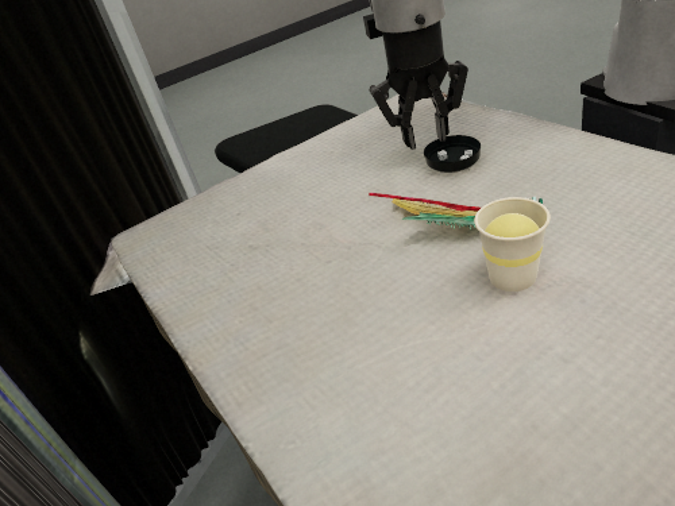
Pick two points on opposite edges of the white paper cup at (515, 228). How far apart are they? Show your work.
Physical span ≈ 6.4 cm
Opposite edges: (476, 228), (545, 228)
Apparent span = 545 − 476 = 69 px
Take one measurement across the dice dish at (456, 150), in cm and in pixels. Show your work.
Physical span ≈ 8.6 cm
Opposite edges: (423, 153), (480, 153)
Apparent span = 480 − 423 = 57 px
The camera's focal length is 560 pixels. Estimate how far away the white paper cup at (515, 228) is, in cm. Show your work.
Depth = focal length × physical span / apparent span = 560 × 6.4 / 69 = 51.9 cm
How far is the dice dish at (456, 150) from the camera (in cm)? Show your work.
Depth = focal length × physical span / apparent span = 560 × 8.6 / 57 = 84.5 cm
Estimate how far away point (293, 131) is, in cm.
165.1
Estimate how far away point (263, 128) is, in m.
1.713
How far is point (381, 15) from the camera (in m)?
0.680
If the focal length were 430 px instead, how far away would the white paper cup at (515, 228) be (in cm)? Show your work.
Depth = focal length × physical span / apparent span = 430 × 6.4 / 69 = 39.9 cm
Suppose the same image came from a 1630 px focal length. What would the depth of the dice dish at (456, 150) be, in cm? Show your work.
Depth = focal length × physical span / apparent span = 1630 × 8.6 / 57 = 245.9 cm
